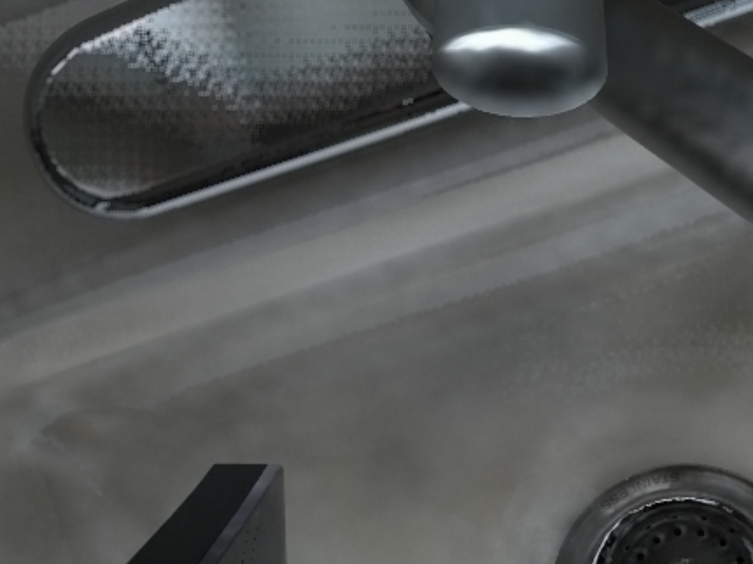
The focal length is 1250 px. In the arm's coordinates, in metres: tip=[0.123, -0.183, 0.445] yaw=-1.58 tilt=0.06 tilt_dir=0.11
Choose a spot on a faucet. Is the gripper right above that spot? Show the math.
Faucet: pixel (119, 84)
Going straight down, the gripper lands at: (527, 273)
Gap right in the picture: about -0.105 m
Gap up in the picture: about 0.062 m
Picture right, in the arm's axes = (cos(yaw), sin(yaw)) = (cos(-1.58), sin(-1.58)) = (-0.009, -1.000)
Picture up, in the arm's axes = (-sin(yaw), cos(yaw)) = (1.000, -0.009)
Move = gap right * picture right + gap up * picture up = -0.105 * (-0.009, -1.000) + 0.062 * (1.000, -0.009) = (0.063, 0.104) m
New position = tip + move = (0.123, -0.183) + (0.063, 0.104) = (0.186, -0.079) m
Distance to move = sqrt(0.063^2 + 0.104^2) = 0.122 m
Lined up (within 0.02 m)? 0.122 >= 0.02, so no
